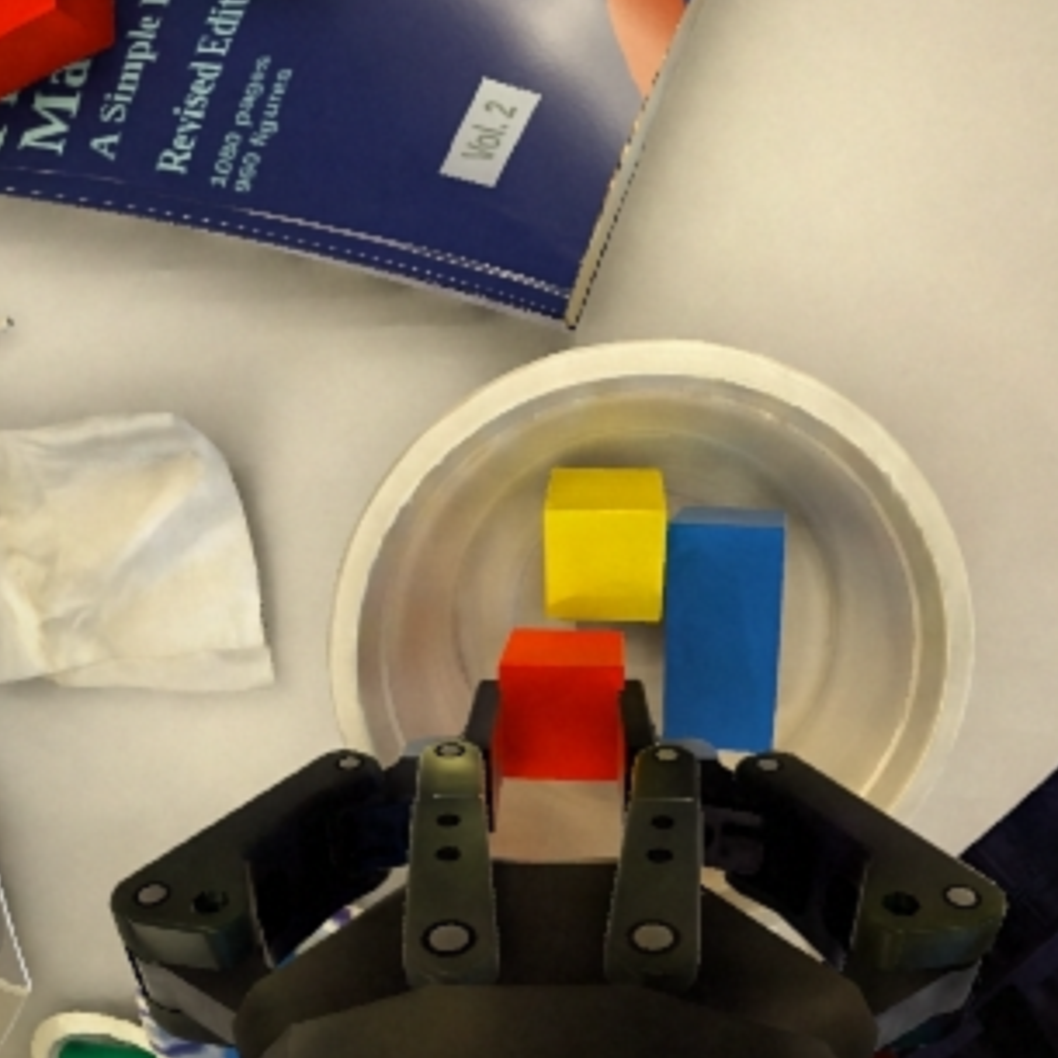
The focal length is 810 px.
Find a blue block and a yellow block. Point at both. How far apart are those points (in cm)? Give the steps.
Blue block: at (730, 587), depth ≈ 19.7 cm
Yellow block: at (619, 574), depth ≈ 19.8 cm
Difference across the image ≈ 2.8 cm
Depth difference = 19.8 - 19.7 = 0.1 cm
Straight-line distance = √(difference across the image² + depth difference²) = √(2.8² + 0.1²) = 2.8 cm
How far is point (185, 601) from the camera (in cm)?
23.6
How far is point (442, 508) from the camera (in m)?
0.194
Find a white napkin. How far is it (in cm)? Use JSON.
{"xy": [112, 581], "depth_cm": 23.3}
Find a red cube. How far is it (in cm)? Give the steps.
Position in the image: (570, 719)
Opposite edges: (561, 632), (561, 779)
Size in the image = 779 - 632 = 147 px
Physical size ≈ 3.7 cm
Distance from the camera = focal length · physical size / size in the image = 810 · 3.7 / 147 = 20.4 cm
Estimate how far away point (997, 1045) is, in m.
1.000
